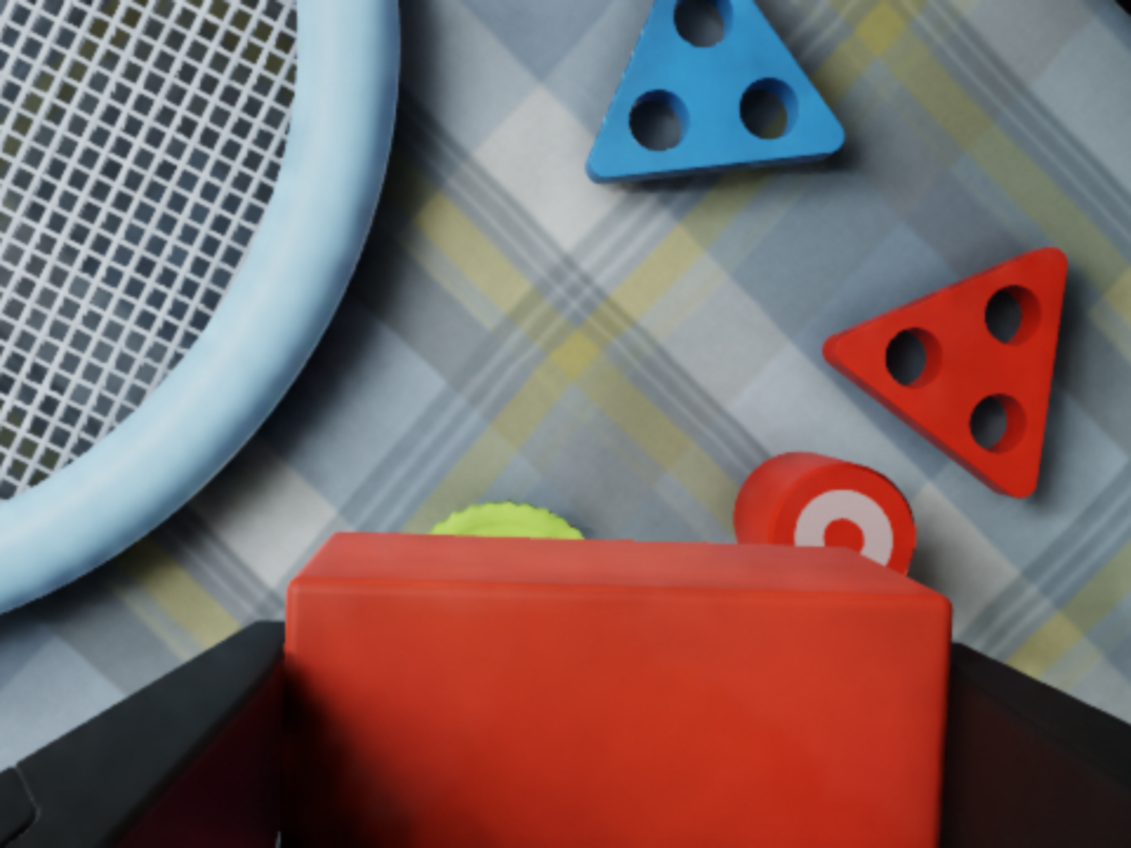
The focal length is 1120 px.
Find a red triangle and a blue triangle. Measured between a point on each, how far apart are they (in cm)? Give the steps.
Red triangle: pixel (960, 305), depth ~ 22.3 cm
Blue triangle: pixel (708, 100), depth ~ 21.8 cm
Gap in the image plane ~ 6.5 cm
Depth gap = 22.3 - 21.8 = 0.5 cm
Distance = sqrt(gap in the image plane**2 + depth gap**2) = sqrt(6.5**2 + 0.5**2) = 6.5 cm
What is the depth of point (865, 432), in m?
0.233
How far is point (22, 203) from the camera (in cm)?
21.1
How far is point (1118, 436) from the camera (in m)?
0.236
